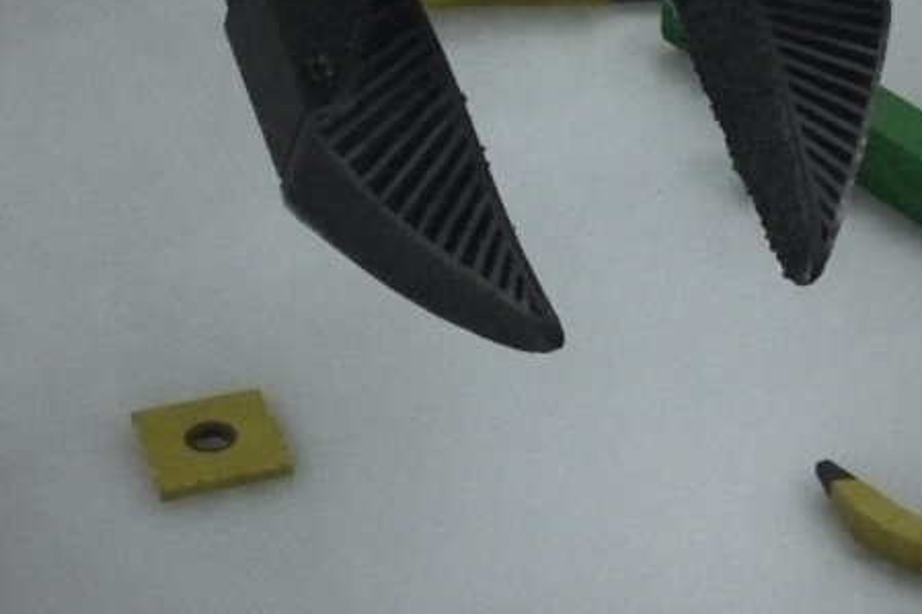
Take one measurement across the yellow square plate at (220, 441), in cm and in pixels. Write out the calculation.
True span ≈ 2.8 cm
Endpoints: (143, 457), (278, 430)
Span in the image = √((278 - 143)² + (457 - 430)²) = 138 px
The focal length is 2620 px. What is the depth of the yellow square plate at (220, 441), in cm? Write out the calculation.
Distance from the camera = focal length · true span / span in the image = 2620 · 2.8 / 138 = 53.2 cm
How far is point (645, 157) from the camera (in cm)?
65.0
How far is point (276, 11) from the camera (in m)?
0.423
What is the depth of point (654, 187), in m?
0.638
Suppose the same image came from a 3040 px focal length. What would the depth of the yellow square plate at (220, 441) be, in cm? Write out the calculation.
Distance from the camera = focal length · true span / span in the image = 3040 · 2.8 / 138 = 61.7 cm
